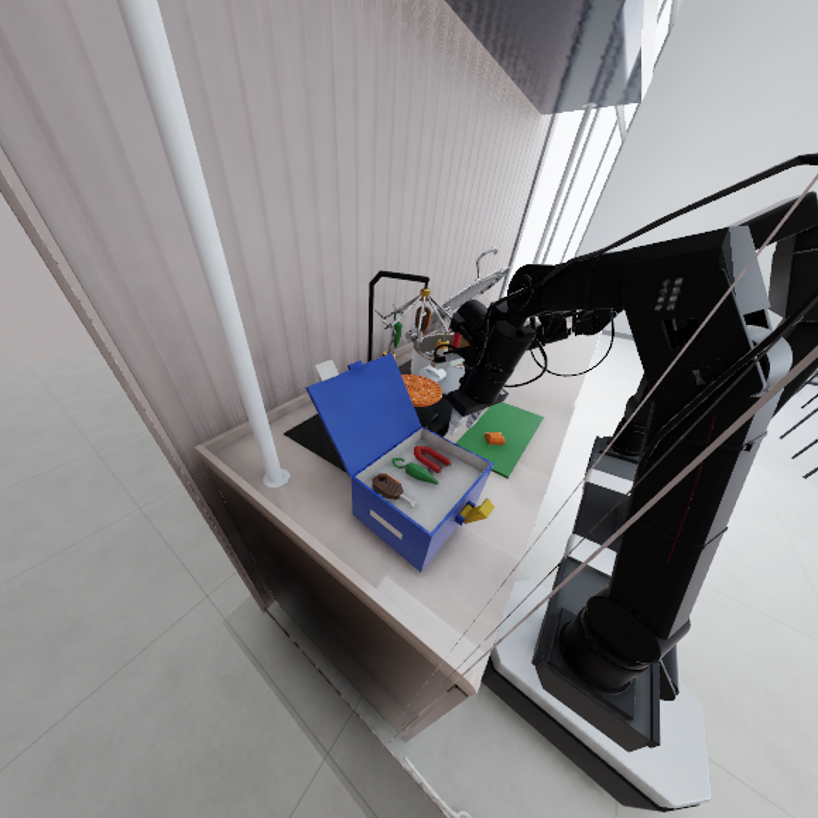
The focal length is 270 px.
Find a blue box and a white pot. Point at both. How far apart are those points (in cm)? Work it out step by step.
Blue box: pixel (382, 409), depth: about 51.7 cm
White pot: pixel (464, 297), depth: about 94.7 cm
Offset across the image: about 53.4 cm
Depth offset = 94.7 - 51.7 = 43.0 cm
Total distance = sqrt(offset across the image^2 + depth offset^2) = sqrt(53.4^2 + 43.0^2) = 68.6 cm
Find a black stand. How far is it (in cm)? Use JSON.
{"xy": [427, 291], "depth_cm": 57.2}
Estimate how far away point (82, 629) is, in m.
1.161
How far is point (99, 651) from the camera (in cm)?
110.4
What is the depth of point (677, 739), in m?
0.780
